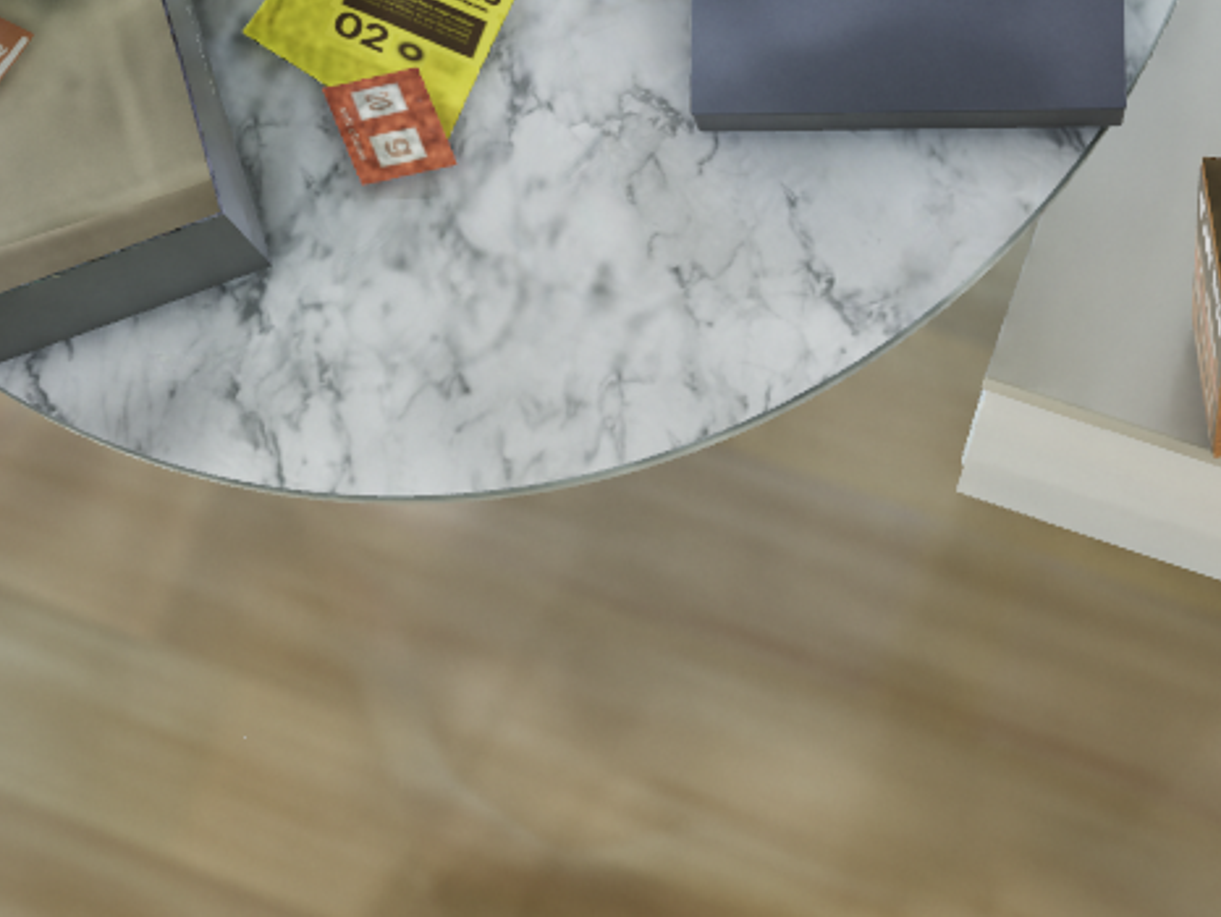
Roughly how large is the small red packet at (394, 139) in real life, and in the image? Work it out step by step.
True size ≈ 7.0 cm
Edges: (370, 79), (409, 175)
Size in pixels = √((409 - 370)² + (175 - 79)²) = 104 px
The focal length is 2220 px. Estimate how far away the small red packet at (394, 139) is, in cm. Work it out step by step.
Distance from the camera = focal length · true size / size in pixels = 2220 · 7.0 / 104 = 149.4 cm
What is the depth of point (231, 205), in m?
1.348
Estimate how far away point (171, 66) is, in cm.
146.4
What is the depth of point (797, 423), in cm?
209.0
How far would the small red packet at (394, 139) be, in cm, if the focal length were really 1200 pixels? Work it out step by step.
Distance from the camera = focal length · true size / size in pixels = 1200 · 7.0 / 104 = 80.8 cm
